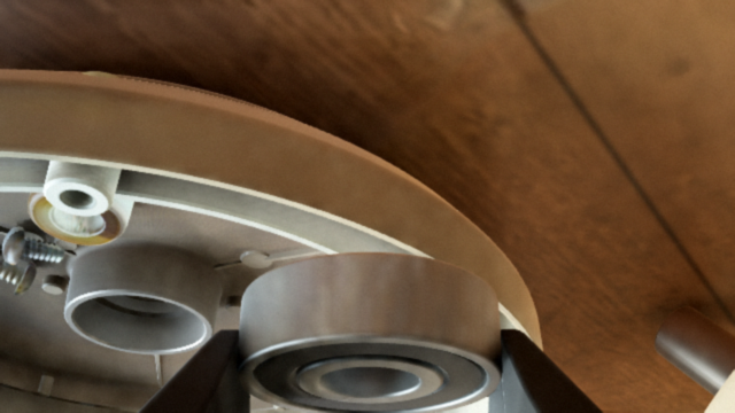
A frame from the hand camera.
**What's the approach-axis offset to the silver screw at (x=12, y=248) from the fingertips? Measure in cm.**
In the pointing direction, the distance still to close between the jaws and the silver screw at (x=12, y=248) is 8cm.

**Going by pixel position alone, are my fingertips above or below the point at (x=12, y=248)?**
The fingertips appear below the point at (x=12, y=248) in the shot.

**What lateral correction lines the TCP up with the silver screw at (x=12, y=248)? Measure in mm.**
With respect to the gripper tips, the lateral displacement of the silver screw at (x=12, y=248) is 81mm left.

